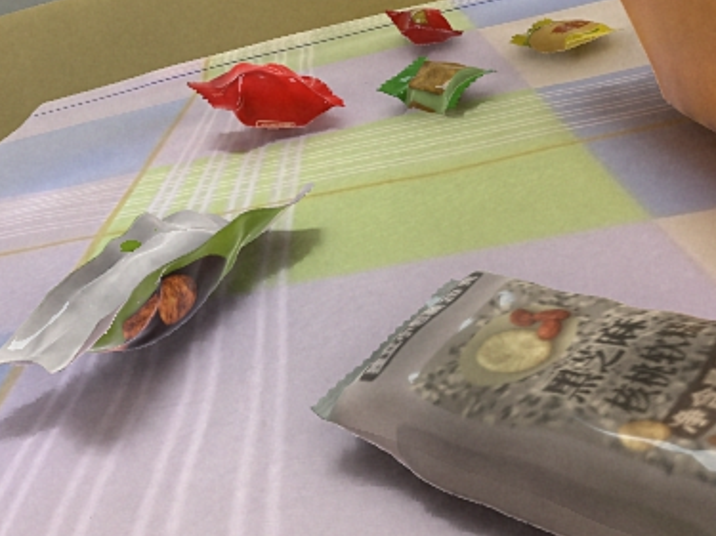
**What's the depth to the white snack pack at (132, 268)? Roughly is fine. Tell me briefly.**
19cm, roughly.

**Depth of pixel (646, 109) from the viewer? Roughly is fine. Tell me briefly.**
Estimated at 29cm.

**Which lies at the greater depth: the yellow wrapped candy at (548, 39) or the grey snack packet at (564, 374)? Tell me briefly.**
The yellow wrapped candy, by depth.

**What's the range from the camera to the green wrapped candy at (432, 81)? Roughly is fine. Tell me briefly.**
I'd say 34cm.

**is the camera less than 76cm away from the red packet at (273, 86)
(Y/N)**
Y.

**distance the white snack pack at (132, 268) and the green wrapped candy at (432, 81)
Roughly is fine. Tell me briefly.**
~18cm

